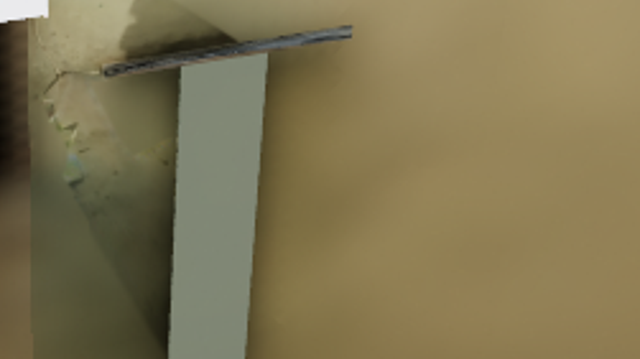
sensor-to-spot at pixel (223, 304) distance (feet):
15
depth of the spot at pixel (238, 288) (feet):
15
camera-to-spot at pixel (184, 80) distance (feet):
13
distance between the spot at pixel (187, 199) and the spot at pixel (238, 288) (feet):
1
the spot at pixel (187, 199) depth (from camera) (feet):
14
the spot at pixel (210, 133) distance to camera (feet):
14
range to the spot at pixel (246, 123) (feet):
14
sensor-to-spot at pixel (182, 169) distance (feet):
14
